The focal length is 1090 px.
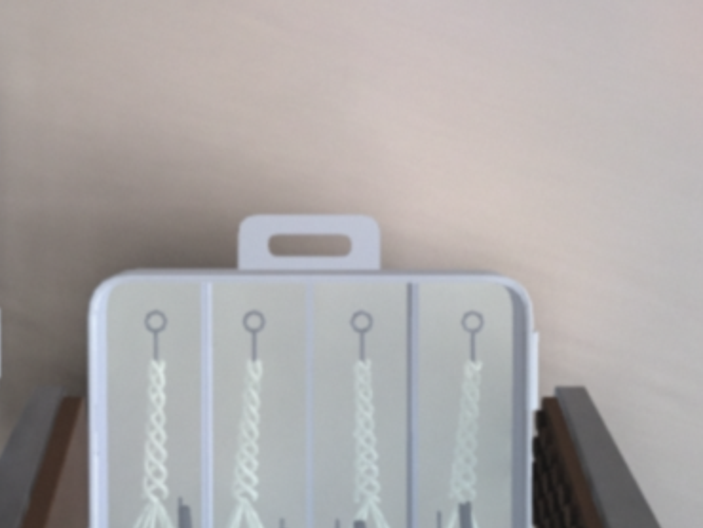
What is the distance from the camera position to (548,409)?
16.0 cm

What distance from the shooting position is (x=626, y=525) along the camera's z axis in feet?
0.455

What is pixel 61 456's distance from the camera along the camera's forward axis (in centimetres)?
14.8

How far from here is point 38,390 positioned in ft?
0.522

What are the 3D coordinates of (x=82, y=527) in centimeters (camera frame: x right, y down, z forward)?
(-3.9, 3.8, 16.0)

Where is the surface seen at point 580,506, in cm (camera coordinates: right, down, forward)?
(2.9, 3.1, 14.3)

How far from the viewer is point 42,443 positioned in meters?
0.149

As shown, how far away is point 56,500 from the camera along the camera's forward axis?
142mm

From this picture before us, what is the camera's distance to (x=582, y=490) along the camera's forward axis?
0.476ft

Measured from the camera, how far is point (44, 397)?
0.517ft

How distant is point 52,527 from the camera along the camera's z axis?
14.0cm
